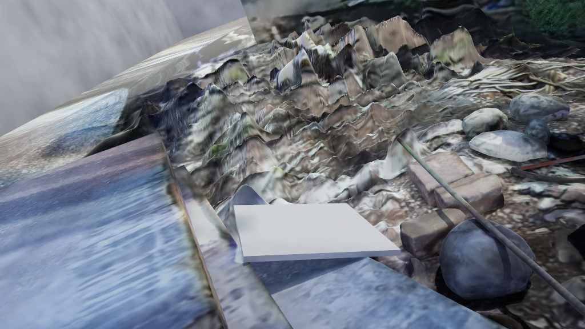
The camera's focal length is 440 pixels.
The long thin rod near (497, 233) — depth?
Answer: 57.7 centimetres.
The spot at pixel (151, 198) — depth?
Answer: 81.7 centimetres.
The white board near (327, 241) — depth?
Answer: 68.4 centimetres.
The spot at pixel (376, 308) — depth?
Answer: 54.6 centimetres.
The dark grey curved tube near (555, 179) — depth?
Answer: 75.9 centimetres.
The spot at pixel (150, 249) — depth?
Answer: 61.7 centimetres.
